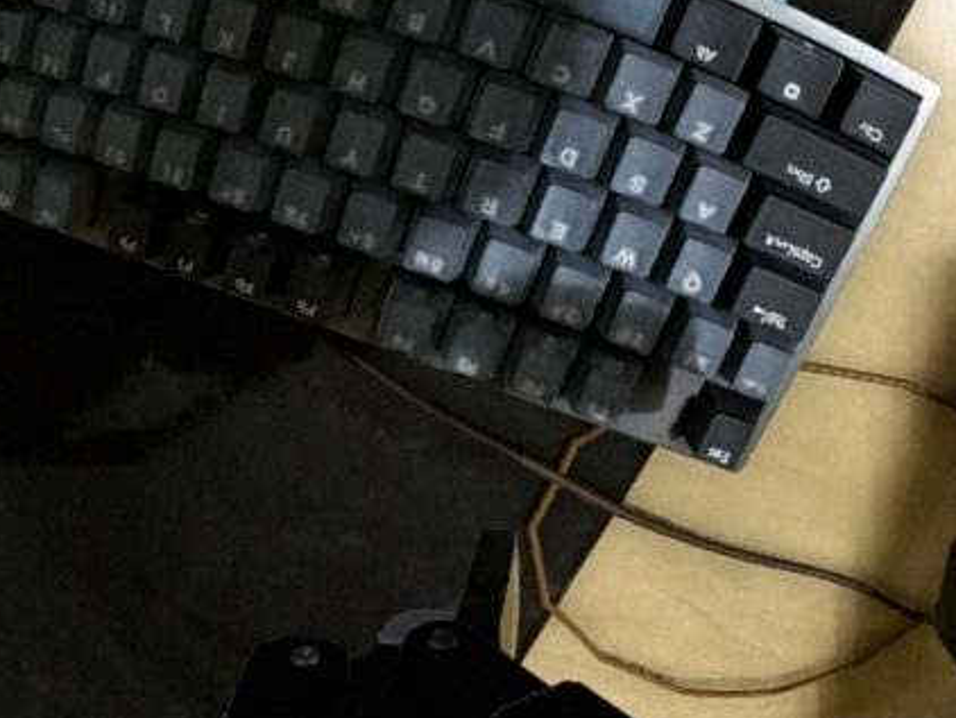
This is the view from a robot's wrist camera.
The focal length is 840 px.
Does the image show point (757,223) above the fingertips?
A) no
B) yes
B
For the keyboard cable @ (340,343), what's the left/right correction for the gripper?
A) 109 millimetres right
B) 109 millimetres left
B
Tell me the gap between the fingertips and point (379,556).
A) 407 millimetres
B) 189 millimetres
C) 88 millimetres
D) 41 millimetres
B
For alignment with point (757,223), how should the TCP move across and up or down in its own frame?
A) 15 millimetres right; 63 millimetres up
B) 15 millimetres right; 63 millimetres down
A
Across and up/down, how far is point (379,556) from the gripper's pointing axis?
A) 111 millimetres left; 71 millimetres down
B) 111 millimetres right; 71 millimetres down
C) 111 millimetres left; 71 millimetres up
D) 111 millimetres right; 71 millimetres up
A
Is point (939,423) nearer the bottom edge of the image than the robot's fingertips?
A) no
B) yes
A
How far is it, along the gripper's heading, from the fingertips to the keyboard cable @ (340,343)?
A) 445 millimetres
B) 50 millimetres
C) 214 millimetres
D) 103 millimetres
D
